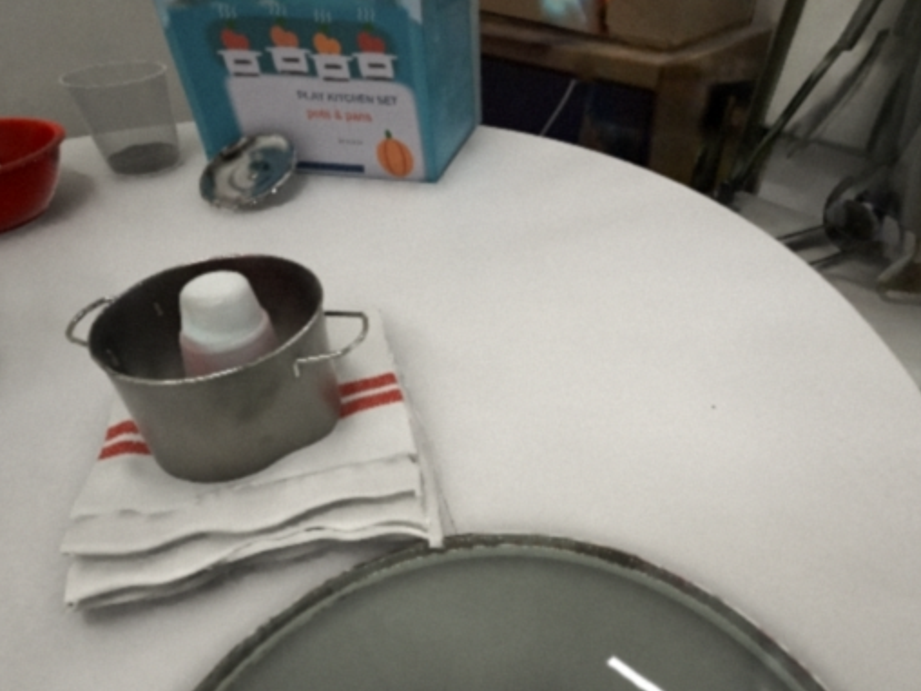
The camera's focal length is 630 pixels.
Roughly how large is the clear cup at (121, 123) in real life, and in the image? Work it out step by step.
Physical size ≈ 11.5 cm
Opposite edges: (110, 61), (131, 175)
Apparent size = √((131 − 110)² + (175 − 61)²) = 116 px
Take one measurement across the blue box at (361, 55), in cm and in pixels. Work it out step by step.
Physical size ≈ 28.3 cm
Opposite edges: (174, 60), (480, 53)
Apparent size = √((480 − 174)² + (60 − 53)²) = 306 px
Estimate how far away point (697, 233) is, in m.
0.49
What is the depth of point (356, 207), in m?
0.54
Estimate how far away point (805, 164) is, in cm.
100.4
